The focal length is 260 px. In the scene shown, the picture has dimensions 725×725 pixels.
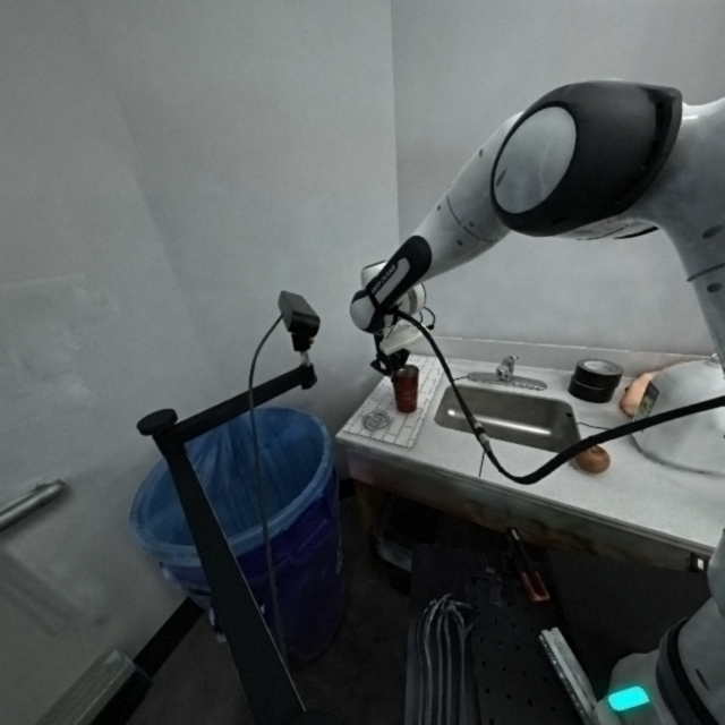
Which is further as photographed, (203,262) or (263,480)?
(263,480)

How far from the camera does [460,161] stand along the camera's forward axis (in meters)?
0.879

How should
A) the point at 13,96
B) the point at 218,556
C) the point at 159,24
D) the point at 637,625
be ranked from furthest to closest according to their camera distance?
the point at 159,24, the point at 13,96, the point at 637,625, the point at 218,556

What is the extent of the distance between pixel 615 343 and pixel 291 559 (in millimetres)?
1204

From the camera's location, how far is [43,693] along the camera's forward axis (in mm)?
736

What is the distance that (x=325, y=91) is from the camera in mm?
833

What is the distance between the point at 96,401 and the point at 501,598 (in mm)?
1094

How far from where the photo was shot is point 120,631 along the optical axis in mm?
885

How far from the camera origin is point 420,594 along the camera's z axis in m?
0.465

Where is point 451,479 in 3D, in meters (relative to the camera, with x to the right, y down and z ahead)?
(0.236, 0.311, 0.693)

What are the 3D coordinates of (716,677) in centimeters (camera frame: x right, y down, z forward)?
(28.6, 25.5, 21.1)

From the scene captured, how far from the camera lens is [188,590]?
62.9cm

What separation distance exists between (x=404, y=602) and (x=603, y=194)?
57.98 inches

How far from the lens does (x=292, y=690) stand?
0.137m

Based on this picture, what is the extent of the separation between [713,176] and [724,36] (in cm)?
93.7

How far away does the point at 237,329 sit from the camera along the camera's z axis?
1046 millimetres
